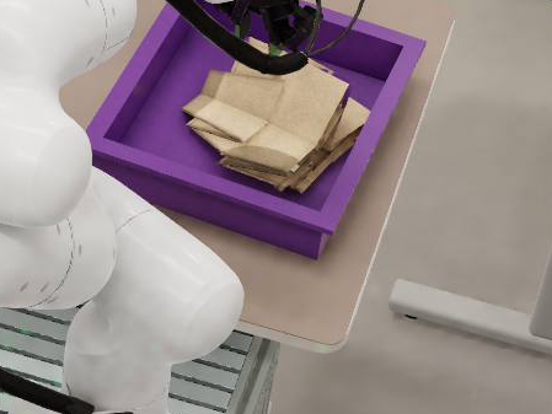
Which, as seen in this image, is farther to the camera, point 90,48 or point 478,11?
point 478,11

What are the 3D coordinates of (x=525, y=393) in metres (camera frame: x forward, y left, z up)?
(3.616, -0.391, -0.293)

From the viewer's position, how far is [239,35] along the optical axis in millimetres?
2507

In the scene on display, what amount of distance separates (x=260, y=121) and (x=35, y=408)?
0.421m

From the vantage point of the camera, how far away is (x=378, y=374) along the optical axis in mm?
3609

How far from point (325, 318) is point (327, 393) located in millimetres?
1061

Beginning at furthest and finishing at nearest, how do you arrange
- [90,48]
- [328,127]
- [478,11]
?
[478,11], [328,127], [90,48]

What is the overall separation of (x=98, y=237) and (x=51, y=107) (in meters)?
0.208

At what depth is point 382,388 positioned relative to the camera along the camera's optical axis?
141.32 inches

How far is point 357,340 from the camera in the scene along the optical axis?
3.652 m

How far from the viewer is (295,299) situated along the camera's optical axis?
2.537 metres

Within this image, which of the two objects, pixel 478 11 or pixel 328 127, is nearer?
pixel 328 127

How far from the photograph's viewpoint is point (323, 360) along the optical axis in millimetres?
3616

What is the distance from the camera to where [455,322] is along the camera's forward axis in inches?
144.13

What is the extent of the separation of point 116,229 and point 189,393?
1.433ft

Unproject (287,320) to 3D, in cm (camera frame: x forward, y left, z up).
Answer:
(251.5, -1.2, -12.3)

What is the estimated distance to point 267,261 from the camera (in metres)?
2.572

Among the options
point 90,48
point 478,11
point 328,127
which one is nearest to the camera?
point 90,48

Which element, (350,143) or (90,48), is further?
(350,143)

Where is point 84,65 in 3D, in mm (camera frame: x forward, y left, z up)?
(2010, 167, 123)

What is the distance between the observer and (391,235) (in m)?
3.822

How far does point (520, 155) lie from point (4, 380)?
1840 millimetres

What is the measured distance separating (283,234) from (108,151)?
0.214m
